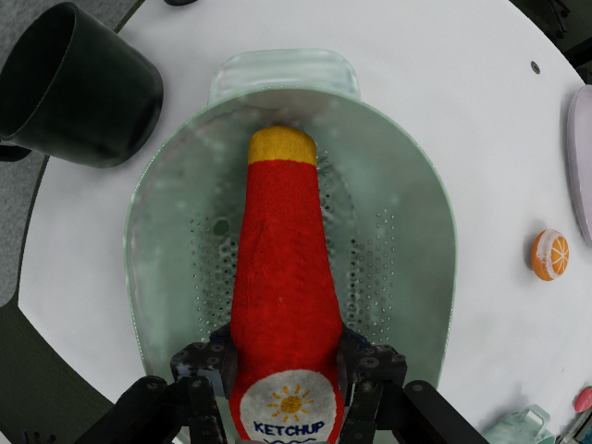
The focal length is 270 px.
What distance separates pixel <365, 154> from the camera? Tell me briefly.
Maybe 6.5 in.

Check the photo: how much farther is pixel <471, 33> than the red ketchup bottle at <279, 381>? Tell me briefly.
It's 3.3 in deeper.

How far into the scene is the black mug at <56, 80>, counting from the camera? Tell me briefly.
It's 3.6 in away.

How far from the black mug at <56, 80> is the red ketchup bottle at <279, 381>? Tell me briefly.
It's about 8.2 in.

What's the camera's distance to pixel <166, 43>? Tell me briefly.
Maybe 8.2 in.

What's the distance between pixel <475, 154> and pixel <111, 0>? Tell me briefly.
Approximately 16.7 in.

